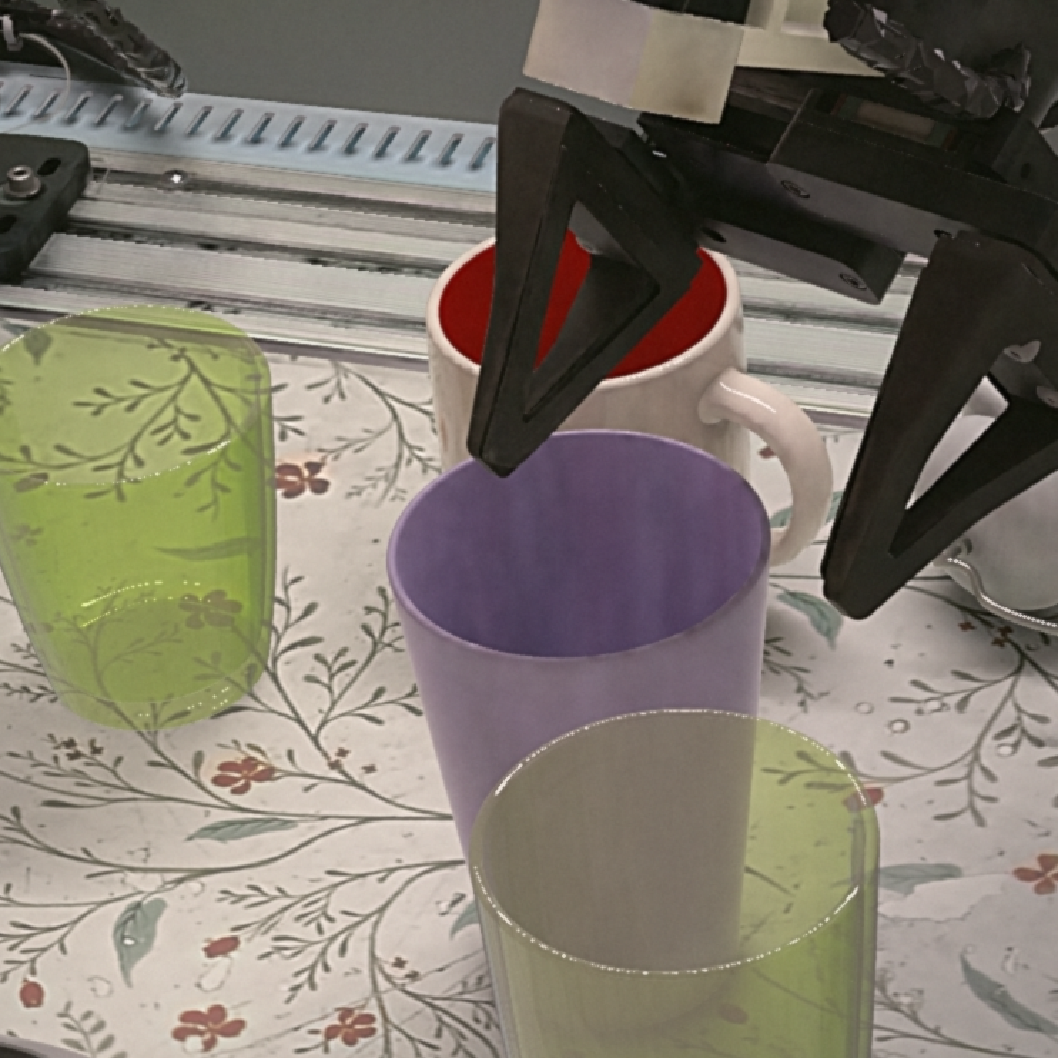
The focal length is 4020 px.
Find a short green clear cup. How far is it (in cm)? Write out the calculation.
Pixel: (131, 561)
Endpoints: (108, 306), (130, 729)
Apparent size = √((130 − 108)² + (729 − 306)²) = 424 px
Physical size ≈ 11.4 cm
Distance from the camera = focal length × physical size ÷ apparent size = 4020 × 11.4 ÷ 424 = 108.1 cm
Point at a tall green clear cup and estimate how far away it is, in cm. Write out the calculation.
Pixel: (682, 966)
Endpoints: (506, 1055), (871, 1055)
Apparent size = 871 − 506 = 365 px
Physical size ≈ 7.6 cm
Distance from the camera = focal length × physical size ÷ apparent size = 4020 × 7.6 ÷ 365 = 83.7 cm
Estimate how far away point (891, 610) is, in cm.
109.2
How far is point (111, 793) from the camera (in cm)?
107.0
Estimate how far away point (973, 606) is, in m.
1.090
